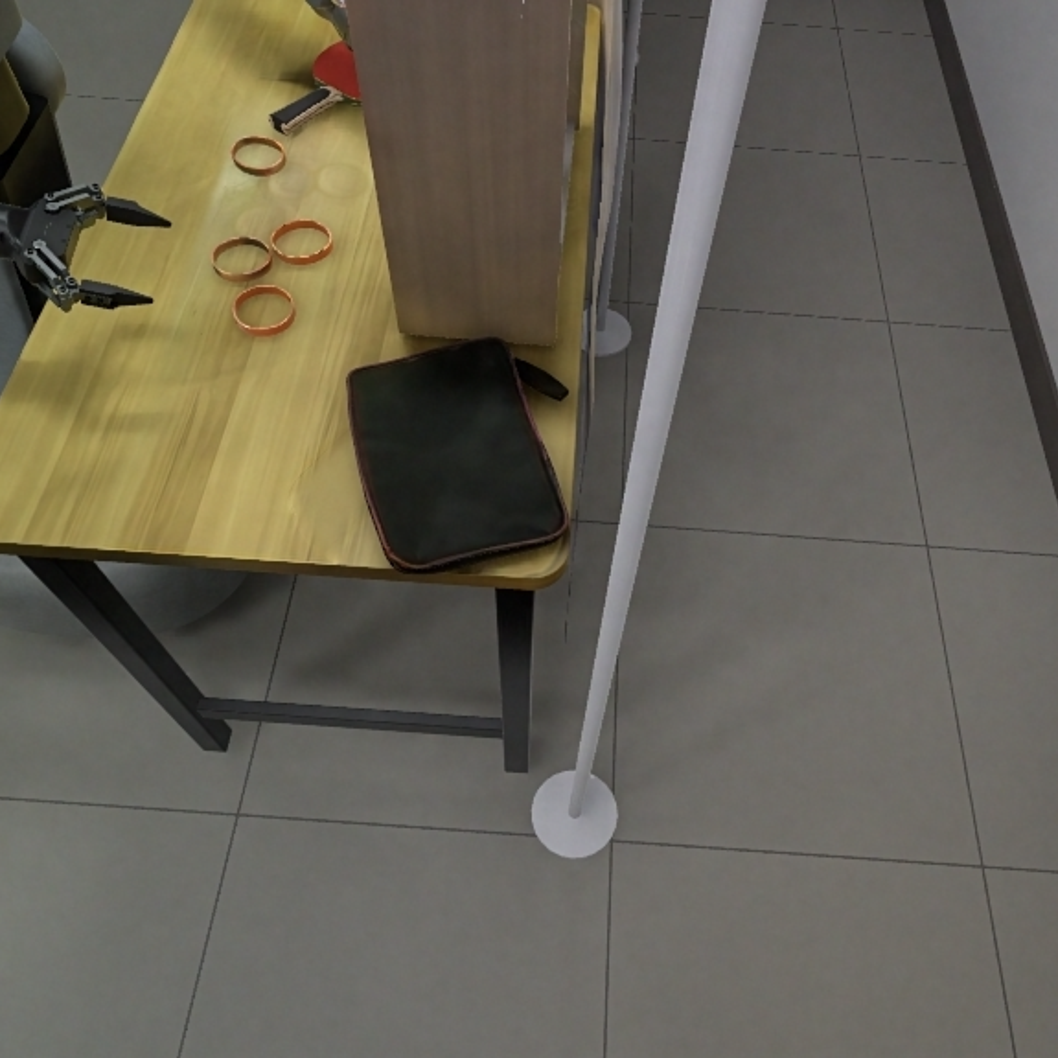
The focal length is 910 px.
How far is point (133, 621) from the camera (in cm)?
113.1
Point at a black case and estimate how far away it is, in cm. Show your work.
Position in the image: (471, 429)
Endpoints: (360, 479), (538, 435)
Apparent size = √((538 − 360)² + (479 − 435)²) = 183 px
Real size ≈ 18.4 cm
Distance = focal length × real size / apparent size = 910 × 18.4 / 183 = 91.5 cm
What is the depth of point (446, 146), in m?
0.80
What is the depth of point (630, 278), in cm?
211.9
